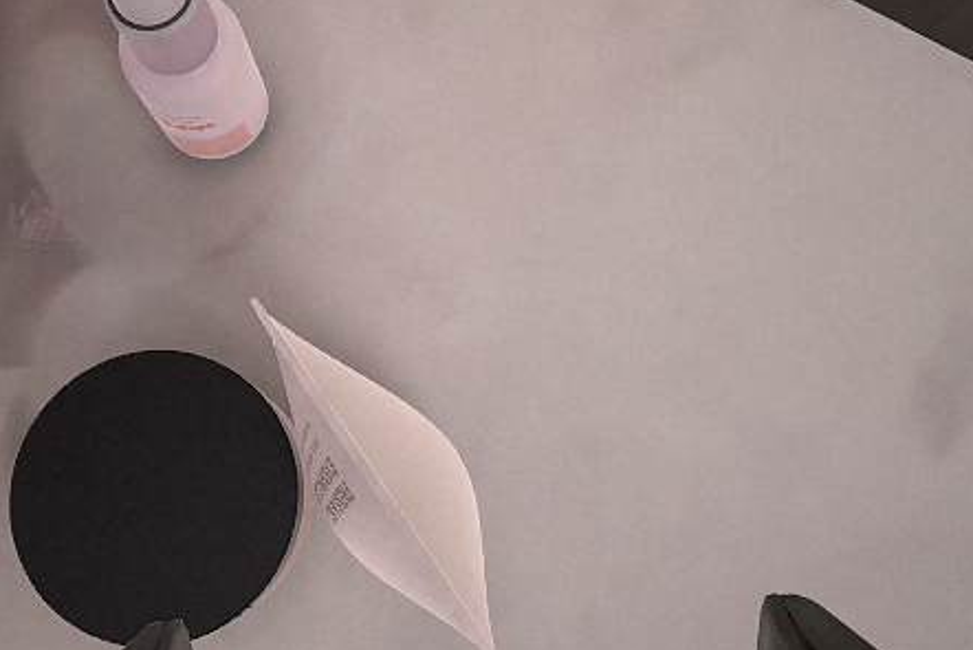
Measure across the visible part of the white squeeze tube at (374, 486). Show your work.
True span ≈ 3.6 cm
Opposite edges: (332, 529), (435, 426)
Span in the image = √((435 − 332)² + (529 − 426)²) = 146 px
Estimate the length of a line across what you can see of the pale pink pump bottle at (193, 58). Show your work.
True span ≈ 3.6 cm
Opposite edges: (135, 90), (242, 33)
Span in the image = √((242 − 135)² + (90 − 33)²) = 121 px
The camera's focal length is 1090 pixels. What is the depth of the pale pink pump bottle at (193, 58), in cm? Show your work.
Distance = focal length × true span / span in the image = 1090 × 3.6 / 121 = 32.4 cm
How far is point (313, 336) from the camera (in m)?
0.356
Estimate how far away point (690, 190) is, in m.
0.360
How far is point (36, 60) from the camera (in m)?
0.381
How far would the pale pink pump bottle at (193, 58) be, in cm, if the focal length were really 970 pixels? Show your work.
Distance = focal length × true span / span in the image = 970 × 3.6 / 121 = 28.9 cm
